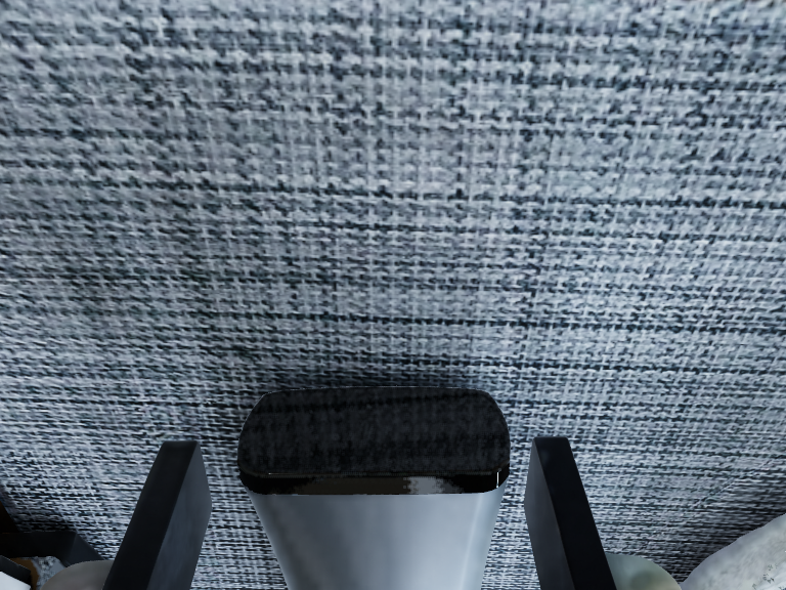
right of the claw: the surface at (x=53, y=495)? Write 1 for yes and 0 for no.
0
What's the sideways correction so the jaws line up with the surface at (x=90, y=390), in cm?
left by 6.2 cm
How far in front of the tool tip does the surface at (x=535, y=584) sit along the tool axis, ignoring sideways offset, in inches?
0.5 in
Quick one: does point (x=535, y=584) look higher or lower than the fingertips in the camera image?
lower
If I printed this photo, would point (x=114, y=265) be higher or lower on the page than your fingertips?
higher
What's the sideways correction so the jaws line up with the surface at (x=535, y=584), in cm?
right by 4.8 cm
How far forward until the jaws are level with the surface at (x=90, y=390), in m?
0.007 m
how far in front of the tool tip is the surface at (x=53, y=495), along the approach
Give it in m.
0.011 m
